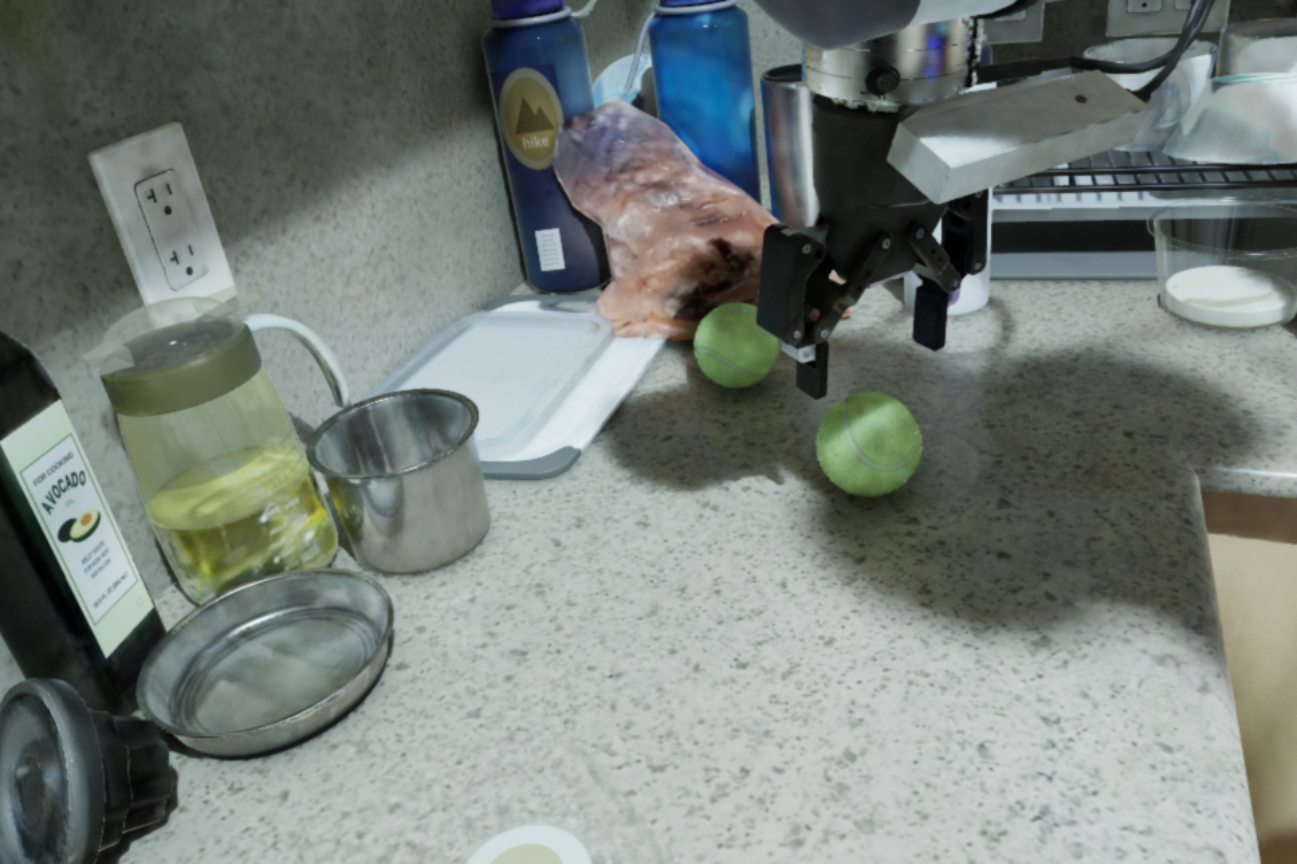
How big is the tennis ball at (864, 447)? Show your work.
True span ≈ 6.6 cm
Edges: (831, 481), (906, 406)
Span in the image = √((906 - 831)² + (481 - 406)²) = 106 px
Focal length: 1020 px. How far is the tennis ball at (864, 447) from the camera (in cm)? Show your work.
Depth = focal length × true span / span in the image = 1020 × 6.6 / 106 = 63.5 cm
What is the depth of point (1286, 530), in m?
0.69
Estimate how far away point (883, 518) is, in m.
0.64
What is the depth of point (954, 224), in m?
0.60
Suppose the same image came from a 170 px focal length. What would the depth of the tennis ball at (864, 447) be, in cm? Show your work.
Depth = focal length × true span / span in the image = 170 × 6.6 / 106 = 10.6 cm
